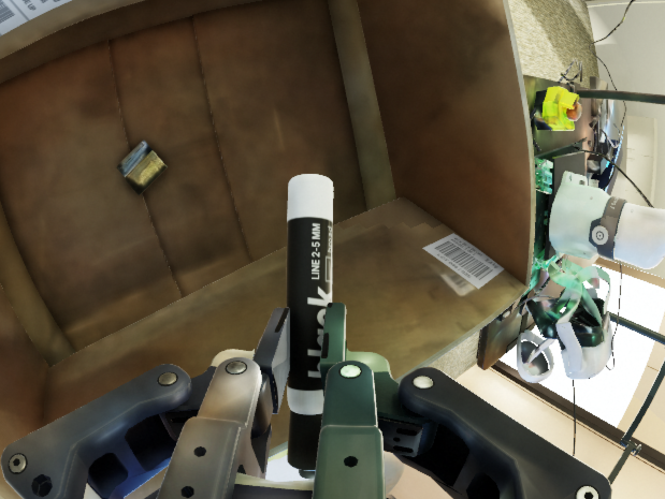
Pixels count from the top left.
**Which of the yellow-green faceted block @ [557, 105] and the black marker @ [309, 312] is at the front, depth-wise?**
the black marker

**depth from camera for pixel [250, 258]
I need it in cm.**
38.8 cm

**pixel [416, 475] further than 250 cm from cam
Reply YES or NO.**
NO

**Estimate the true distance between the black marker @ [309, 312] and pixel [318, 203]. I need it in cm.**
4.1 cm

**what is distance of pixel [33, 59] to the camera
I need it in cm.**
17.8 cm

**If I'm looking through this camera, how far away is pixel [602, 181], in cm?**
65.7 cm

